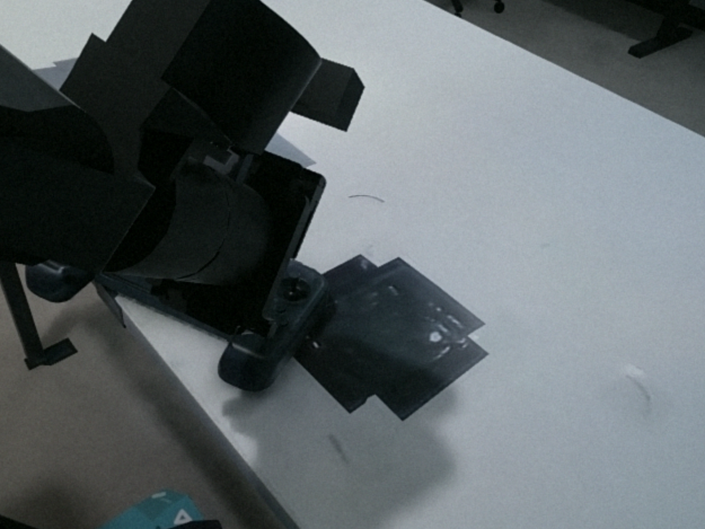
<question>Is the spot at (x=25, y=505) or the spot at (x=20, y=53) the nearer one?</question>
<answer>Looks like the spot at (x=20, y=53).</answer>
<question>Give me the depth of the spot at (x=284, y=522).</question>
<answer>Somewhere near 15.5 inches.</answer>
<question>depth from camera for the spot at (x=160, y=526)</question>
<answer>Close to 42.4 inches.</answer>
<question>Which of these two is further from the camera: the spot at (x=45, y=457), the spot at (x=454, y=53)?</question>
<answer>The spot at (x=45, y=457) is further away.</answer>
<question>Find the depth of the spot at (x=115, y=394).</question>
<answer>That's 51.4 inches.</answer>
